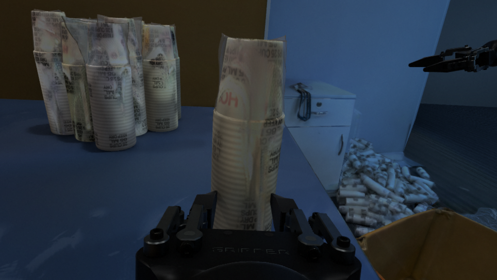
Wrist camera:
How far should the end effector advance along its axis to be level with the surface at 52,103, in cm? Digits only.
21.9
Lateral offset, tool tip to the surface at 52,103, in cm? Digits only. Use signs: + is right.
-28.7
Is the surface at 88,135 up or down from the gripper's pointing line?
up
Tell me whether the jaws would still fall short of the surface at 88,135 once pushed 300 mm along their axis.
No.
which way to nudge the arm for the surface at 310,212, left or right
right
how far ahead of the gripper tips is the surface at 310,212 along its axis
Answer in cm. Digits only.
6.3
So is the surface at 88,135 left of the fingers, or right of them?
left
